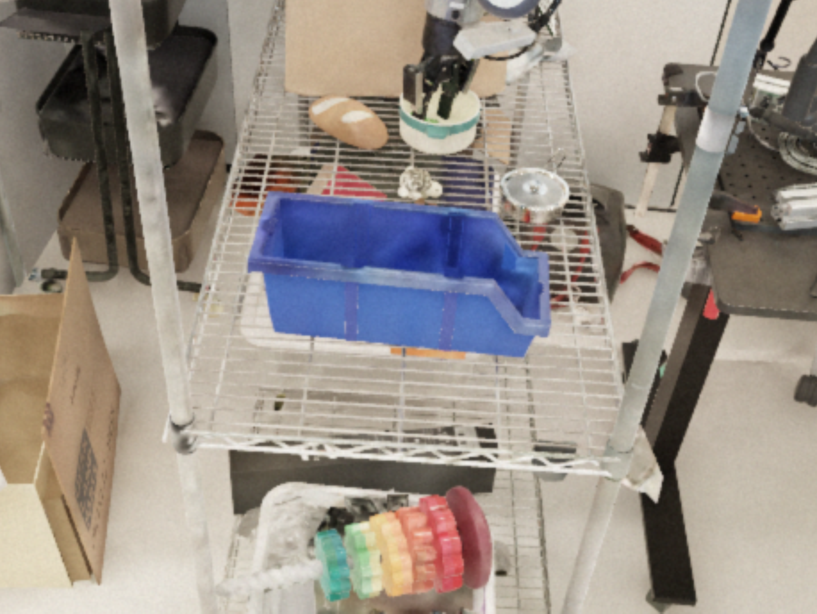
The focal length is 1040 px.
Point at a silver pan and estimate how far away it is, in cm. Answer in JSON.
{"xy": [527, 215], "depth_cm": 148.1}
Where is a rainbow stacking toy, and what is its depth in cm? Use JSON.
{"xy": [420, 547], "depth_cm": 151.8}
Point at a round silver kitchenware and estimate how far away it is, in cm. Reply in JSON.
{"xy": [527, 193], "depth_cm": 149.2}
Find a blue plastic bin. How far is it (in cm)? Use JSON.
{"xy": [452, 302], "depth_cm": 122.5}
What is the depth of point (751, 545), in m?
1.943
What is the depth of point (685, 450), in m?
2.106
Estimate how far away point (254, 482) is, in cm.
176.0
